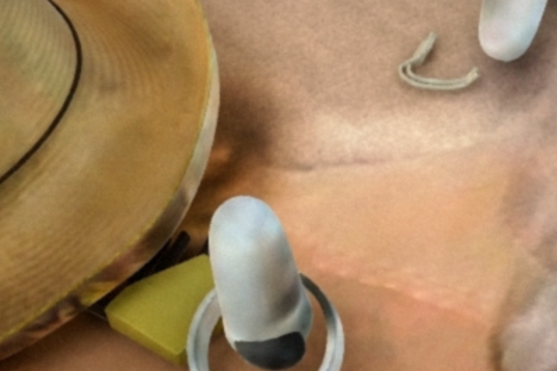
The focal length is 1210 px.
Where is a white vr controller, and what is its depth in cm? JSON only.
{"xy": [242, 265], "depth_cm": 49.5}
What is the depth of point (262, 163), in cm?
67.3
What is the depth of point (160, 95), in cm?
65.3
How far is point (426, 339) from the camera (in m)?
0.593
